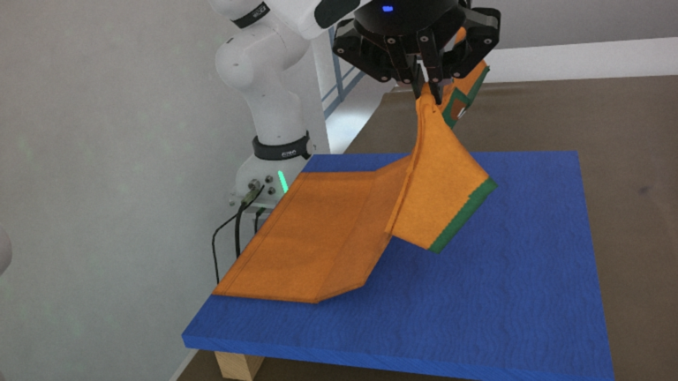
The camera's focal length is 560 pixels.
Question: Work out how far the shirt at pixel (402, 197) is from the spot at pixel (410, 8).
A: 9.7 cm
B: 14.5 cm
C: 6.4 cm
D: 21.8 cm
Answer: D

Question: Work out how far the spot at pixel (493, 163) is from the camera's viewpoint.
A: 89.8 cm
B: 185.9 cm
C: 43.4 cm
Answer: A

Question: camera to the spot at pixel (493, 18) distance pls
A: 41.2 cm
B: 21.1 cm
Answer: A

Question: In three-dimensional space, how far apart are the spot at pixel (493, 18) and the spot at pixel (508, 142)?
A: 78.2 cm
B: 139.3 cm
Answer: A

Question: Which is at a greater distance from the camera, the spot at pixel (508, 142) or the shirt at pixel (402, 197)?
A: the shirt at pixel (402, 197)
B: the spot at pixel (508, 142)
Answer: B

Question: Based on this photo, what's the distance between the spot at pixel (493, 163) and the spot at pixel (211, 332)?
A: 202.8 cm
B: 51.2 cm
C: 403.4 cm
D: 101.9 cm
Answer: B

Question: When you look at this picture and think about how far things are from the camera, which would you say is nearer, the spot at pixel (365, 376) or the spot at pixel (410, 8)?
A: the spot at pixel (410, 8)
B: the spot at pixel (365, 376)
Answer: A

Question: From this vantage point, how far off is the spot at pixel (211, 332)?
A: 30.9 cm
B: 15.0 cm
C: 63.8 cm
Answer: C

